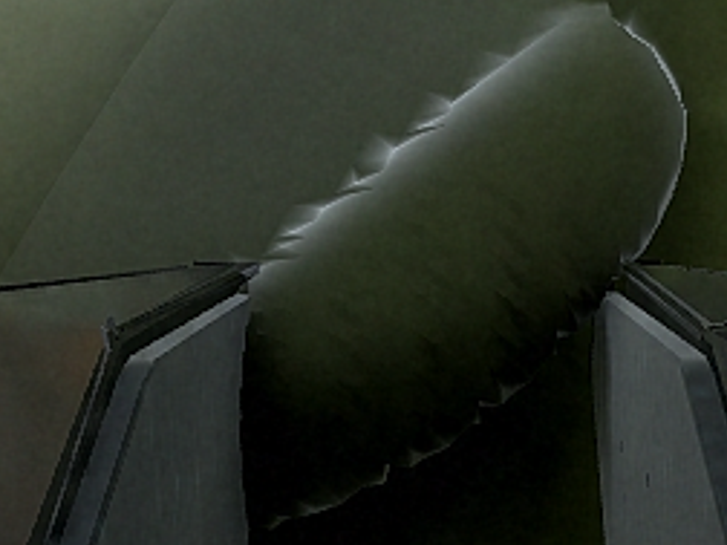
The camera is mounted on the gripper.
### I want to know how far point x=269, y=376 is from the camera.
Point x=269, y=376 sits about 7.7 cm away.

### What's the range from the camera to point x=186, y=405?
6.4 cm from the camera.

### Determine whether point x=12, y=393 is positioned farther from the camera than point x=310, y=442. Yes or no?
no

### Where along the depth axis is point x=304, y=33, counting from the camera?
I'd estimate 10.8 cm.

